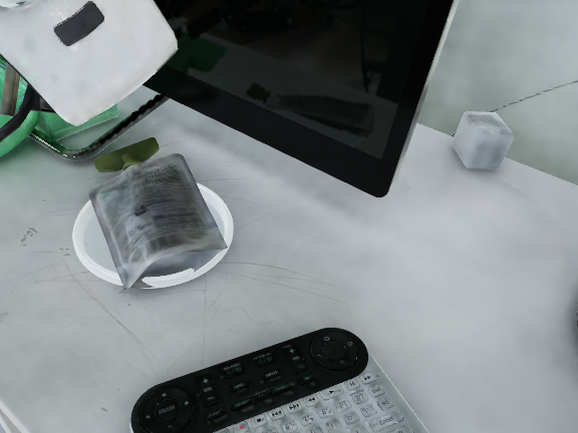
Input: Compare the depth of the sachet and the white block. Which is farther? Answer in a sentence.
Output: The white block is the farther one.
Input: Give me the width of the sachet, please. Report lengths in cm. Tell me briefly.
Output: Close to 7.6 cm.
Input: will need to grip the white block, how wide is it
Report lengths in cm. Tell me briefly.
Output: About 5.1 cm across.
